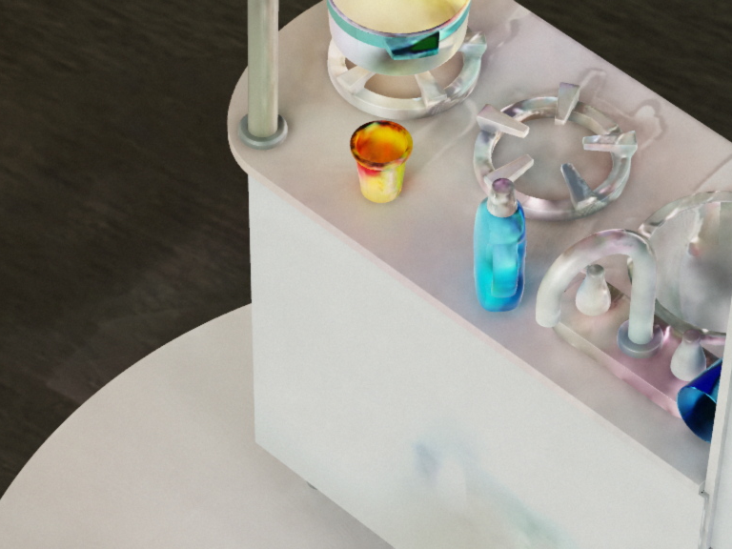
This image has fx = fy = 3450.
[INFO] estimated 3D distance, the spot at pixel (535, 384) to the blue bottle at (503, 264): 0.11 meters
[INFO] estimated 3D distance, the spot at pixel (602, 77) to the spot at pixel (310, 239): 0.30 meters
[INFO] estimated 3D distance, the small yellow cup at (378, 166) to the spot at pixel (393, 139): 0.05 meters
